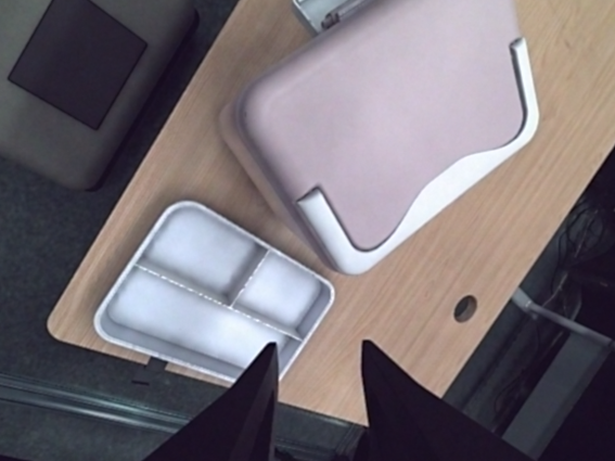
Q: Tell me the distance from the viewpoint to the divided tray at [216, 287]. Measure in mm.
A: Around 351 mm
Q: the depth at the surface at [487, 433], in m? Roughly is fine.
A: Around 0.05 m
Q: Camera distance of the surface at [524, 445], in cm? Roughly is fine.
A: Around 142 cm
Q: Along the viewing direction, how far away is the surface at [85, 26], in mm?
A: Around 579 mm
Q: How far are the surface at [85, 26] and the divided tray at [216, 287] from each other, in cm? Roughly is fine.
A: Around 57 cm
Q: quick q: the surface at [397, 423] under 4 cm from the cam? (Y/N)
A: N
